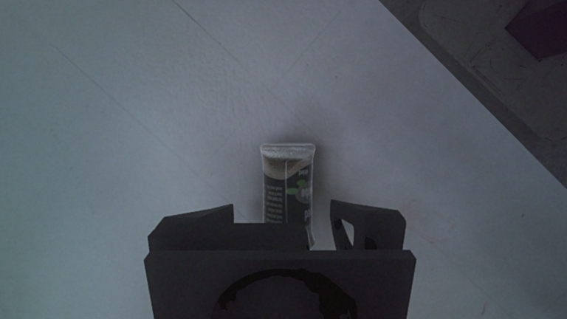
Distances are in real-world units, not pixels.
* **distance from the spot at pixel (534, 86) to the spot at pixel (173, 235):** 35 in.
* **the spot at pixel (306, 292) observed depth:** 4 in.
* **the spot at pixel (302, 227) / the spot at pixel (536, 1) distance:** 33 in.
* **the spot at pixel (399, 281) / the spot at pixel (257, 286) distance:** 2 in.
